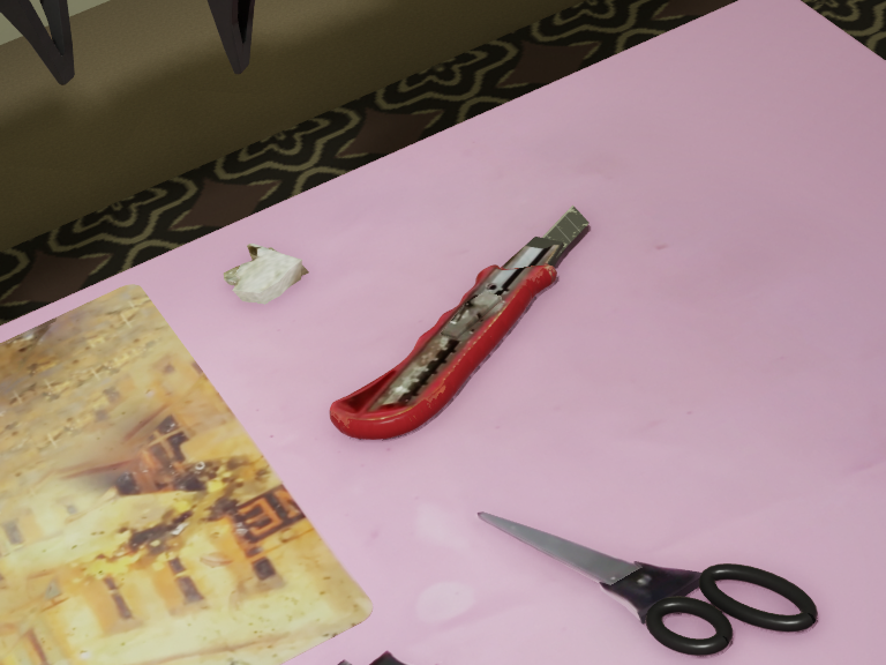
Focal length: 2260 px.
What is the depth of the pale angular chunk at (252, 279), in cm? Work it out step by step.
Real size ≈ 3.6 cm
Opposite edges: (235, 294), (284, 254)
Size in pixels = √((284 - 235)² + (294 - 254)²) = 63 px
Depth = focal length × real size / size in pixels = 2260 × 3.6 / 63 = 129.1 cm
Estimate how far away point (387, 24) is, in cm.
295.4
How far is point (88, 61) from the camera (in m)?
3.042
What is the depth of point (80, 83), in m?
3.000
